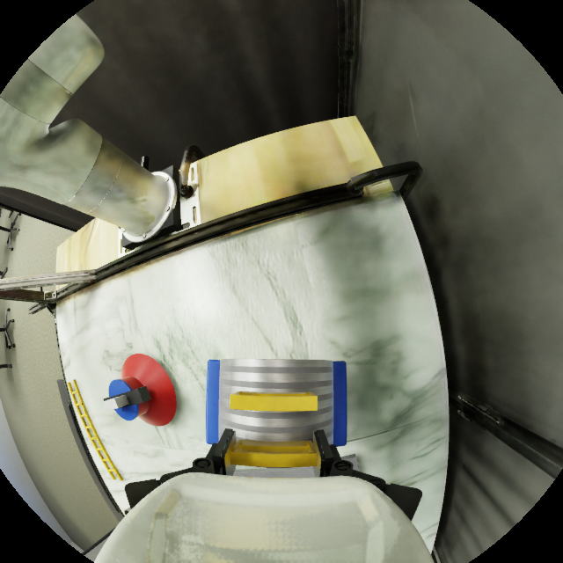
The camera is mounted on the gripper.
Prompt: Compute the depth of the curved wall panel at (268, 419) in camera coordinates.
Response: 6.1 inches.

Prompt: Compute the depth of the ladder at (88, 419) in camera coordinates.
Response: 12.9 inches.

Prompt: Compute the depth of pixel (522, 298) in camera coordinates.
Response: 7.8 inches.

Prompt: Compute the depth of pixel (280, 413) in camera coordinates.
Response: 6.2 inches.

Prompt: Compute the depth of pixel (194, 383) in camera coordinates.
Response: 11.8 inches.

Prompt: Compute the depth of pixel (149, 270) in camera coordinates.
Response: 13.1 inches.

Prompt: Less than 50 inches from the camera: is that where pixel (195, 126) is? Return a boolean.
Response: True

